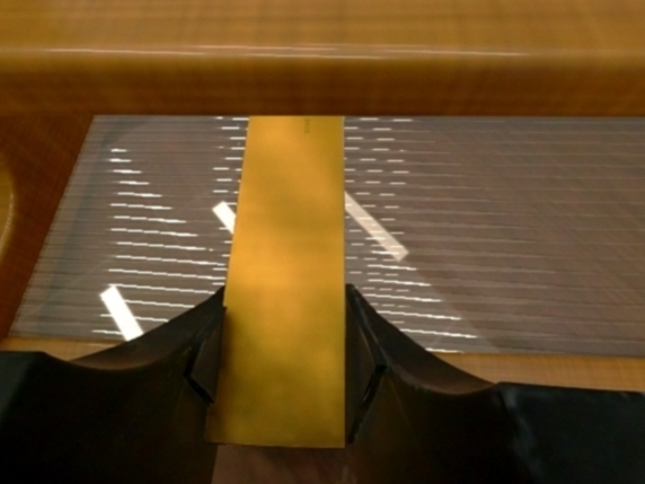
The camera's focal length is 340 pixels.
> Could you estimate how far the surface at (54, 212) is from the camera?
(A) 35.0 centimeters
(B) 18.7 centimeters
B
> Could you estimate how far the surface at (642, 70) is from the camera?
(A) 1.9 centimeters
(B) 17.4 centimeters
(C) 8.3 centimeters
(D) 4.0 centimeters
D
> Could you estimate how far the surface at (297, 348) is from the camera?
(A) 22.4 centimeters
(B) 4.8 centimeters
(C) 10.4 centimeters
C
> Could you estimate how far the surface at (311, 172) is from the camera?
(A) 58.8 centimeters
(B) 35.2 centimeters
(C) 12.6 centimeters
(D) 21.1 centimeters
C
